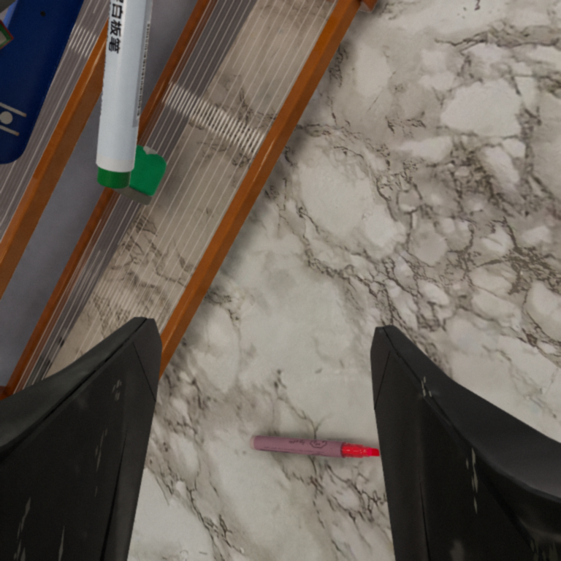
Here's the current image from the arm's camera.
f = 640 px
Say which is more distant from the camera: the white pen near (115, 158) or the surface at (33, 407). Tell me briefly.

That's the white pen near (115, 158).

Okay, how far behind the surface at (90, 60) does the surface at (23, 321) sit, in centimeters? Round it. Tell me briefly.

27 cm behind.

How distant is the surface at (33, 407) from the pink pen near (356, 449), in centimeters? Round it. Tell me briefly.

Roughly 35 cm.

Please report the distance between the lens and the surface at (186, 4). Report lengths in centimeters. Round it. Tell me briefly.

It's about 61 cm away.

